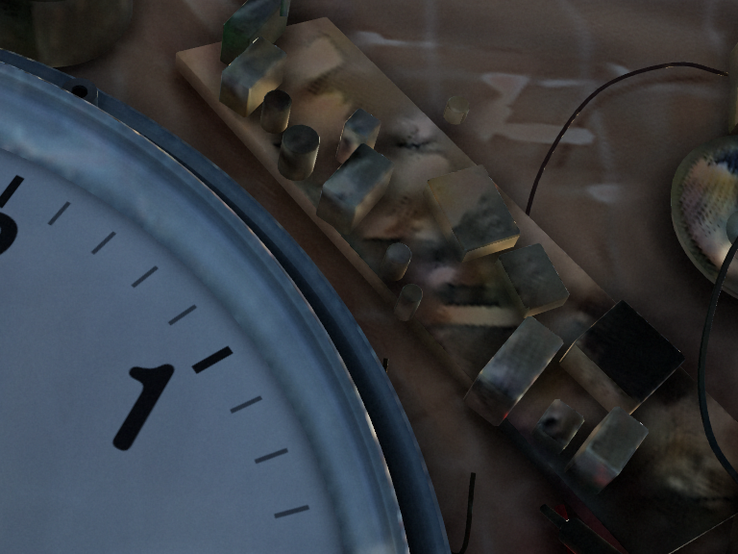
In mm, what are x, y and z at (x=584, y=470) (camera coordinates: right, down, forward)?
(47, 42, 249)

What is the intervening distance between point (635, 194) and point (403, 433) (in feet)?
0.37

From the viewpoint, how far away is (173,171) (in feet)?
0.78

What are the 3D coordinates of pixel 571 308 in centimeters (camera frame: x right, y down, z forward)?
(4.9, 0.8, 27.8)

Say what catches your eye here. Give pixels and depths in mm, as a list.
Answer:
- black probe [578,534]: 242 mm
- long brown circuit board [404,201]: 285 mm

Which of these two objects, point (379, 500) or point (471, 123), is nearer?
point (379, 500)

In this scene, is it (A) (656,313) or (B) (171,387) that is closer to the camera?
(B) (171,387)

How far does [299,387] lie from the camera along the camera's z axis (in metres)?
0.24

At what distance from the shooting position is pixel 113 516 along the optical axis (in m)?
0.22

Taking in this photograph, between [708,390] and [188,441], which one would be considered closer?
[188,441]

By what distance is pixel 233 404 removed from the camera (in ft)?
0.79

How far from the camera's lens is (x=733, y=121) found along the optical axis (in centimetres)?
32.1

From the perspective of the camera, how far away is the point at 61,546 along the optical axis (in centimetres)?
21.9

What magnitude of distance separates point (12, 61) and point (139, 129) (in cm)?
3.3

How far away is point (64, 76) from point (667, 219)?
0.16 meters

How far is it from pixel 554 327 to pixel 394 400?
0.06 metres

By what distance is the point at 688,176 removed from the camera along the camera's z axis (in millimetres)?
291

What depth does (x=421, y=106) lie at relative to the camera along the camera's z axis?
309 mm
